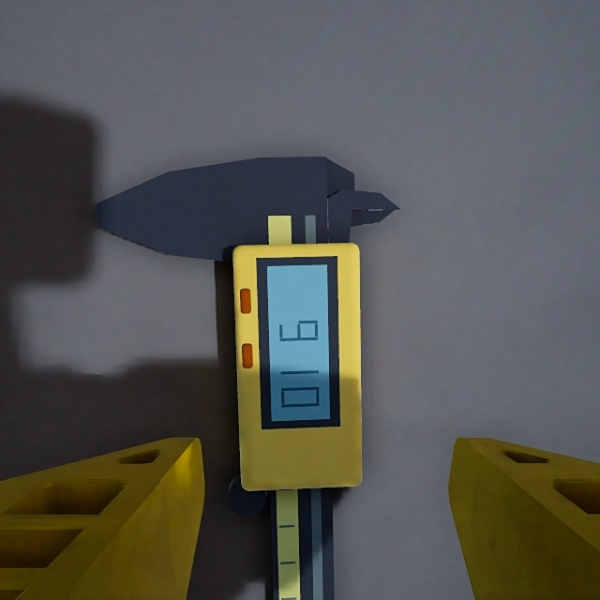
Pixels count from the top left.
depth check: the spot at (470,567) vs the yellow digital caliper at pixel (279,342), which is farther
The yellow digital caliper at pixel (279,342).

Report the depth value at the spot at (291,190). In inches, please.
Approx. 4.8 inches.

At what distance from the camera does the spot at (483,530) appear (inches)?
Approx. 3.0 inches.

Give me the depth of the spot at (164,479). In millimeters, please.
Approx. 68 millimeters.

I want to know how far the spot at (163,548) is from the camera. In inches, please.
Approx. 2.7 inches.

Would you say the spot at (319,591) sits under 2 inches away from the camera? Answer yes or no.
No.

